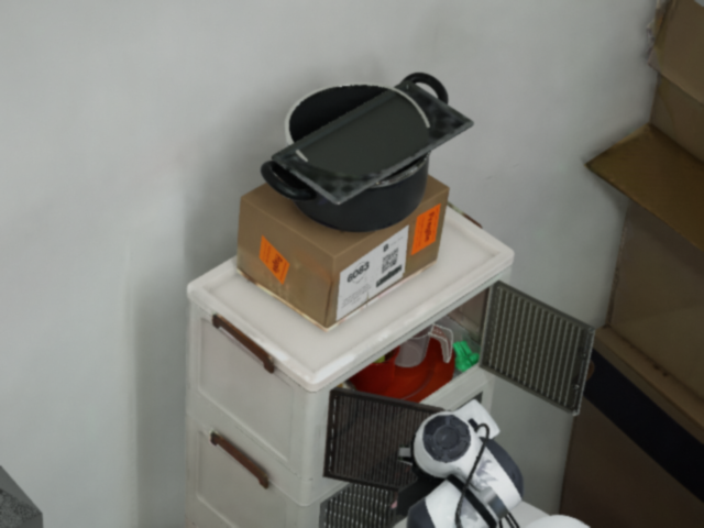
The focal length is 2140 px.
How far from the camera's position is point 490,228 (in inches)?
163.35

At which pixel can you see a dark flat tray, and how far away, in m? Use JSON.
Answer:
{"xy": [338, 162], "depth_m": 3.250}

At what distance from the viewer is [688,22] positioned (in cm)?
398.5

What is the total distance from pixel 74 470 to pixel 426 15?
1.008 m

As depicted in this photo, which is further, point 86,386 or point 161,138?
point 86,386

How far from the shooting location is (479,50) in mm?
3803

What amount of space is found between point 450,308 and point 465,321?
254 mm

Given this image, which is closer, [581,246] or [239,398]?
[239,398]

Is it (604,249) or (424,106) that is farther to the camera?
(604,249)

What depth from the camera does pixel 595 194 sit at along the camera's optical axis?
4312 mm

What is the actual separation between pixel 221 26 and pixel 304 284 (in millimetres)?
425

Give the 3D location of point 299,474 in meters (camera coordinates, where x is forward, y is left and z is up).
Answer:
(3.423, 0.084, -0.337)

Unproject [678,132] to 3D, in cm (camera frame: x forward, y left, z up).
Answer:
(415.9, -63.4, 25.6)

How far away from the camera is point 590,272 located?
4.473 m

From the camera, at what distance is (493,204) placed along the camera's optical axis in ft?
13.479

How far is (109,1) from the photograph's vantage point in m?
3.179

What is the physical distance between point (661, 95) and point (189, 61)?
1172 mm

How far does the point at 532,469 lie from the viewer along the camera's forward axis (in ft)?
15.777
